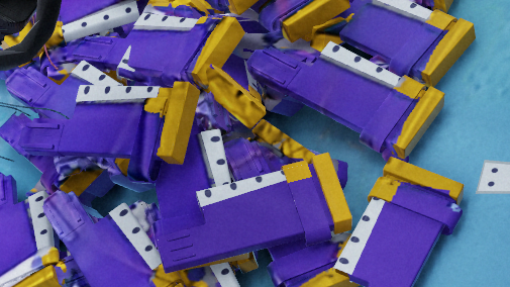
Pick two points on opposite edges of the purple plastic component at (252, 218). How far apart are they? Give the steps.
Actual span: about 8.3 cm
Endpoints: (157, 248), (343, 191)
Apparent span = sqrt((343 - 157)^2 + (248 - 191)^2) = 195 px
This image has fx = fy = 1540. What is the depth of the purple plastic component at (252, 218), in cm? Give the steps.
Distance = focal length * actual span / apparent span = 1540 * 8.3 / 195 = 65.5 cm
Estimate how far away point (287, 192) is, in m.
0.664
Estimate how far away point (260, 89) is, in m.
0.732
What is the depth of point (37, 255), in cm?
70.0
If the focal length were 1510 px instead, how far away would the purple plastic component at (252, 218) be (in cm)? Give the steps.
Distance = focal length * actual span / apparent span = 1510 * 8.3 / 195 = 64.3 cm
